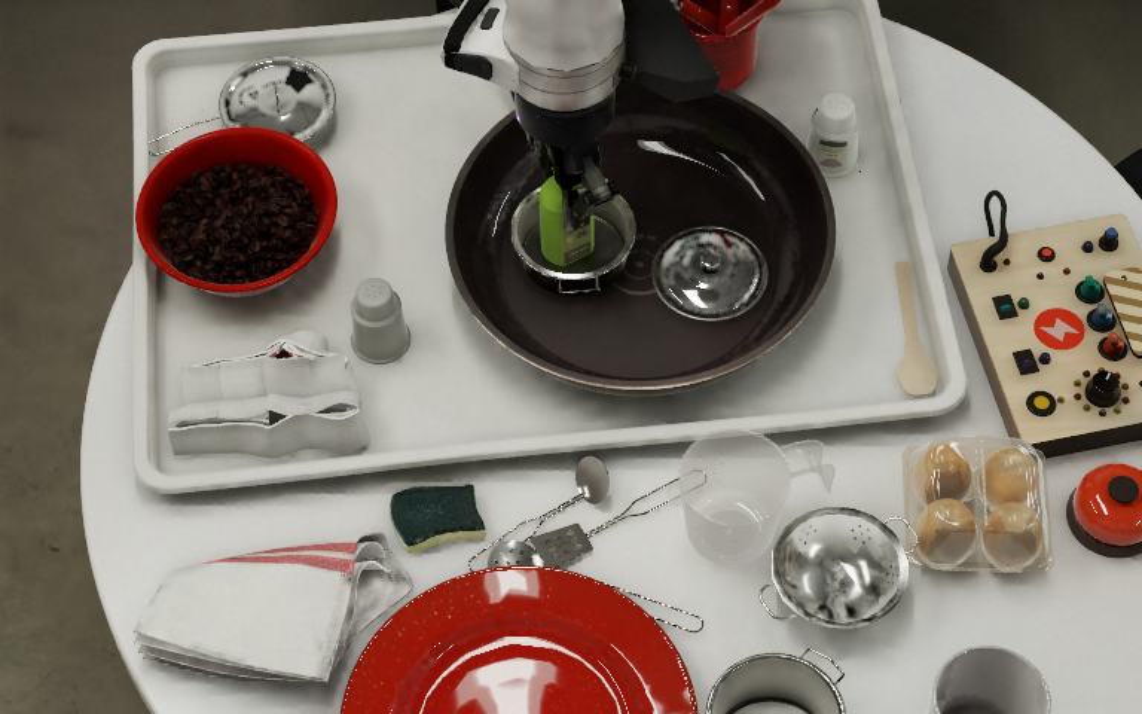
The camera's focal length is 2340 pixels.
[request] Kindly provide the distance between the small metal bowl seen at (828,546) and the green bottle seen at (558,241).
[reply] ~1 ft
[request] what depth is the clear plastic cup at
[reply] 6 ft or so.
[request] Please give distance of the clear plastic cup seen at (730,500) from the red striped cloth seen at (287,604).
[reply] Around 1 ft, point to point.
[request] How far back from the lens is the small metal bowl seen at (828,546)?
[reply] Roughly 6 ft.
